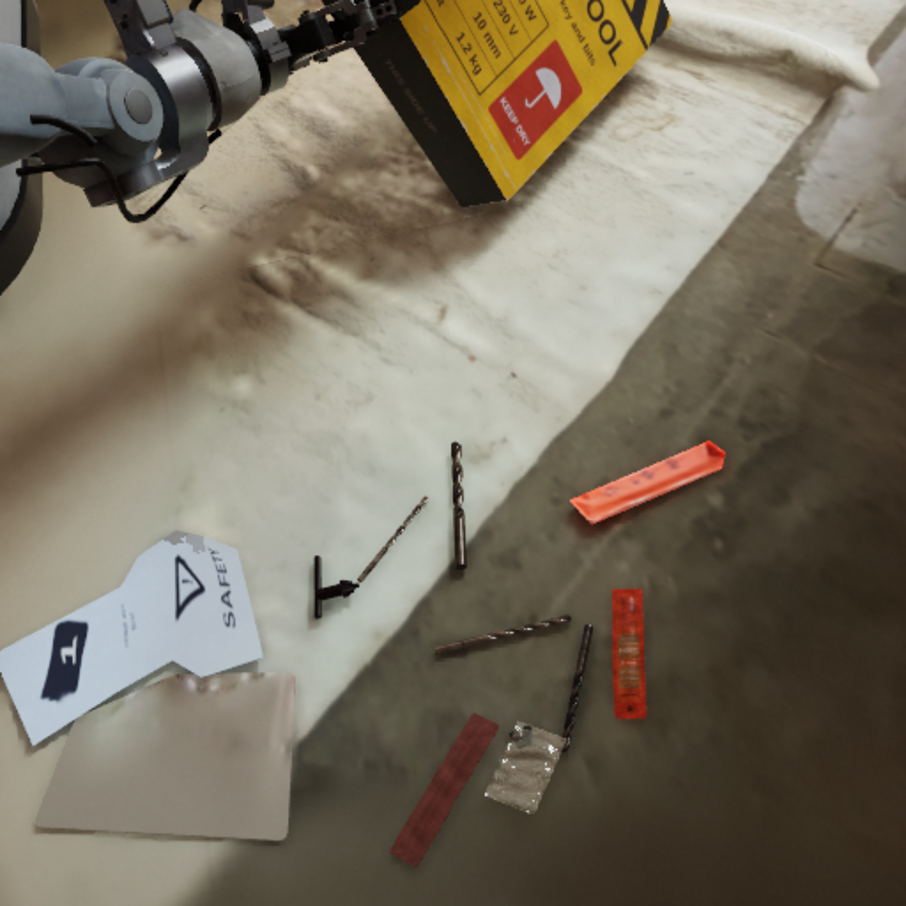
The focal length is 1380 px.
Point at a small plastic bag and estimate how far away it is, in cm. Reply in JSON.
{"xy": [524, 768], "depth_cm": 97.2}
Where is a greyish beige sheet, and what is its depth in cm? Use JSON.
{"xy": [184, 765], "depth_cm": 101.0}
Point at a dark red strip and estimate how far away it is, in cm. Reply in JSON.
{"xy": [420, 827], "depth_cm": 96.3}
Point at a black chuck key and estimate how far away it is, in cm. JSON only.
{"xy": [328, 593], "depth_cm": 107.1}
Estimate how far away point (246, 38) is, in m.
1.10
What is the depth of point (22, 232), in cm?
125.2
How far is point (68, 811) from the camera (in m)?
1.00
